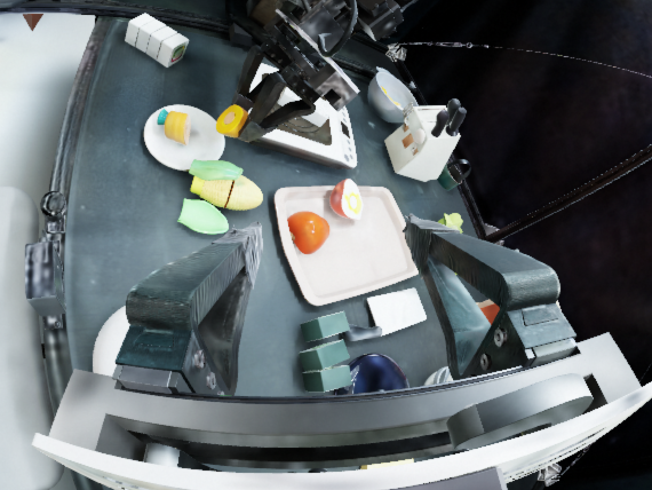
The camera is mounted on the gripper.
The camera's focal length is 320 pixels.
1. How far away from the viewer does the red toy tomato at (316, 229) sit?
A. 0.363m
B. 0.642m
A
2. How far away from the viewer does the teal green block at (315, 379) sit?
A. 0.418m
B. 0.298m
B
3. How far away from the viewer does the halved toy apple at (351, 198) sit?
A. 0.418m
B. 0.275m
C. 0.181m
A
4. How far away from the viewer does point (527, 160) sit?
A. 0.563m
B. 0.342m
A
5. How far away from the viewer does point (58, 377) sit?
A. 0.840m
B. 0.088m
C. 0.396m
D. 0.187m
D
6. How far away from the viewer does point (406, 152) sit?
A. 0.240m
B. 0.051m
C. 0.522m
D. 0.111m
C
